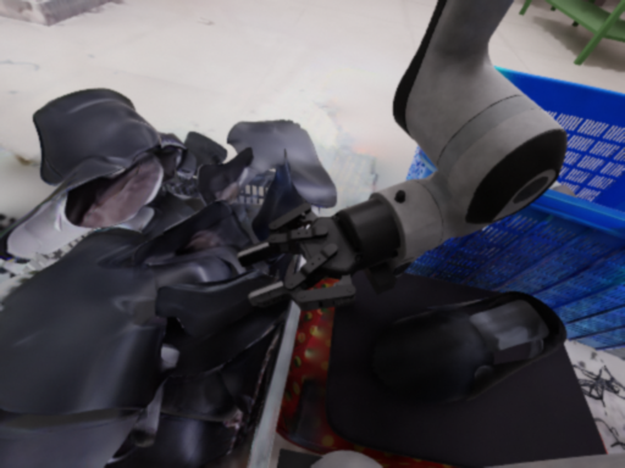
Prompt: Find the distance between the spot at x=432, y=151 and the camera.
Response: ~29.1 centimetres

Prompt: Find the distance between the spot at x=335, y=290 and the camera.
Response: ~28.5 centimetres

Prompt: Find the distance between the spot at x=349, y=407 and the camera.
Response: ~35.7 centimetres

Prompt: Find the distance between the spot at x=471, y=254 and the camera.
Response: ~57.4 centimetres

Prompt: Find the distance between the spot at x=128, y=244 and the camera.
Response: ~36.5 centimetres

